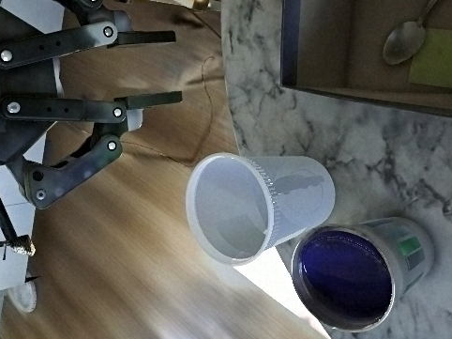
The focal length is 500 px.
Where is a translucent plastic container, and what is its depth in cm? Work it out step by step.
Location: (258, 202)
Endpoints: (185, 207), (329, 214)
Size in pixels = sqrt((329 - 185)^2 + (214 - 207)^2) = 144 px
Physical size ≈ 16.1 cm
Depth = focal length * physical size / size in pixels = 500 * 16.1 / 144 = 55.9 cm
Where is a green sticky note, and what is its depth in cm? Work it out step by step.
Location: (436, 67)
Endpoints: (439, 86), (447, 30)
Size in pixels = sqrt((447 - 439)^2 + (86 - 30)^2) = 57 px
Physical size ≈ 5.0 cm
Depth = focal length * physical size / size in pixels = 500 * 5.0 / 57 = 43.9 cm
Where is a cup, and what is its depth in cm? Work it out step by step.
Location: (415, 253)
Endpoints: (292, 283), (430, 268)
Size in pixels = sqrt((430 - 292)^2 + (283 - 268)^2) = 139 px
Physical size ≈ 13.1 cm
Depth = focal length * physical size / size in pixels = 500 * 13.1 / 139 = 47.1 cm
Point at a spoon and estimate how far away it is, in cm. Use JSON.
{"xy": [401, 38], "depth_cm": 48.7}
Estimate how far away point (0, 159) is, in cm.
25.7
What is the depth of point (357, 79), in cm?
52.8
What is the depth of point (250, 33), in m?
0.630
